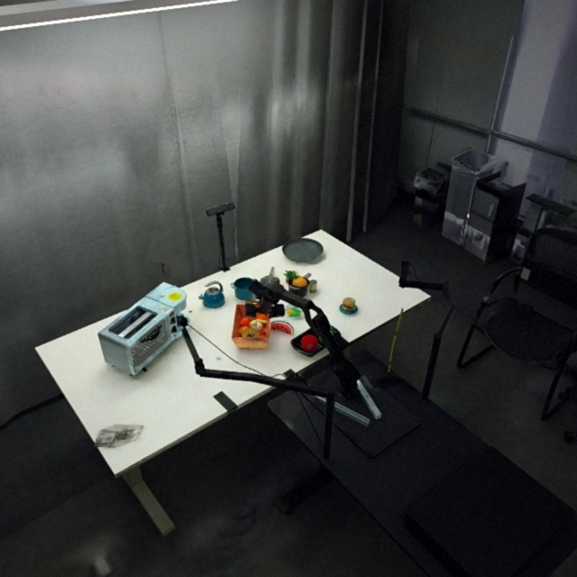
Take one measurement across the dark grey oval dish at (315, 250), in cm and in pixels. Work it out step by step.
Actual span ≈ 25.1 cm
Edge pixels: (282, 250), (323, 250)
Span in pixels = 323 - 282 = 41 px
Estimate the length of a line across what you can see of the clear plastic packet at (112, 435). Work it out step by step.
Actual span ≈ 16.9 cm
Edge pixels: (97, 435), (138, 435)
Span in pixels = 138 - 97 = 41 px
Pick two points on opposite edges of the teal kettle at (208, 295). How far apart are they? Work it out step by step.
Actual span ≈ 13.5 cm
Edge pixels: (198, 298), (222, 293)
Span in pixels = √((222 - 198)² + (298 - 293)²) = 25 px
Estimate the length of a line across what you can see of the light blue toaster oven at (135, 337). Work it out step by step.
Actual span ≈ 47.4 cm
Edge pixels: (105, 362), (186, 297)
Span in pixels = √((186 - 105)² + (362 - 297)²) = 104 px
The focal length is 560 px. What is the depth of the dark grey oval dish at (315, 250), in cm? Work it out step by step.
Depth = focal length × actual span / span in pixels = 560 × 25.1 / 41 = 342.8 cm
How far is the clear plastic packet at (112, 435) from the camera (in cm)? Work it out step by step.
Depth = focal length × actual span / span in pixels = 560 × 16.9 / 41 = 230.8 cm
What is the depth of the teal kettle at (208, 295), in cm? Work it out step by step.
Depth = focal length × actual span / span in pixels = 560 × 13.5 / 25 = 302.4 cm
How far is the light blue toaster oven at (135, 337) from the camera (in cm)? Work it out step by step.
Depth = focal length × actual span / span in pixels = 560 × 47.4 / 104 = 255.2 cm
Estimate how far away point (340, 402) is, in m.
2.488
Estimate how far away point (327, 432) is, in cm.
215.5
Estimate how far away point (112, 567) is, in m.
2.631
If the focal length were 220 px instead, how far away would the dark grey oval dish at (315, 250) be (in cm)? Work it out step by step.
Depth = focal length × actual span / span in pixels = 220 × 25.1 / 41 = 134.7 cm
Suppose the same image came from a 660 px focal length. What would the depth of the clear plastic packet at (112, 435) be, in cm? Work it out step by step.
Depth = focal length × actual span / span in pixels = 660 × 16.9 / 41 = 272.0 cm
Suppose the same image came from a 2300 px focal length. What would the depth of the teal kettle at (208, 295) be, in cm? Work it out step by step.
Depth = focal length × actual span / span in pixels = 2300 × 13.5 / 25 = 1242.0 cm
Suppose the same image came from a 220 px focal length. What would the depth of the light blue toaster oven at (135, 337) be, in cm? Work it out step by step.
Depth = focal length × actual span / span in pixels = 220 × 47.4 / 104 = 100.3 cm
